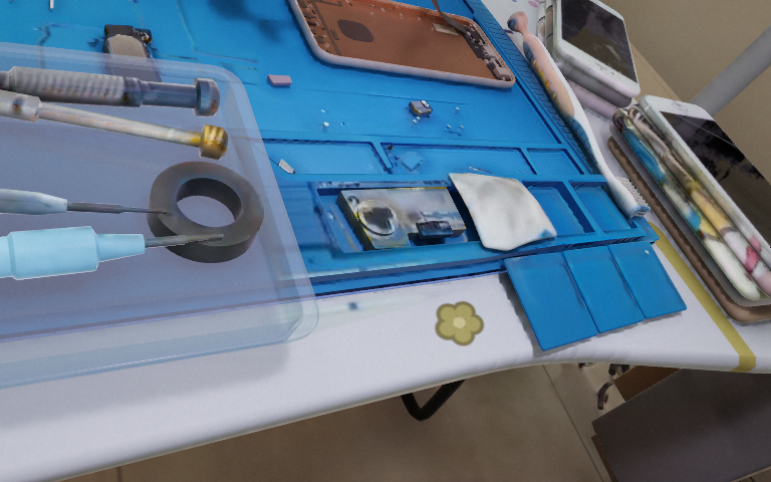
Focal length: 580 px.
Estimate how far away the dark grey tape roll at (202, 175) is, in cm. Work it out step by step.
Real size ≈ 3.7 cm
Edge pixels: (149, 198), (260, 226)
Size in the image = √((260 − 149)² + (226 − 198)²) = 114 px
Depth = focal length × real size / size in the image = 580 × 3.7 / 114 = 18.8 cm
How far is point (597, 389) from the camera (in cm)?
92.2
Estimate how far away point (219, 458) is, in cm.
59.9
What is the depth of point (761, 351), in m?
0.34
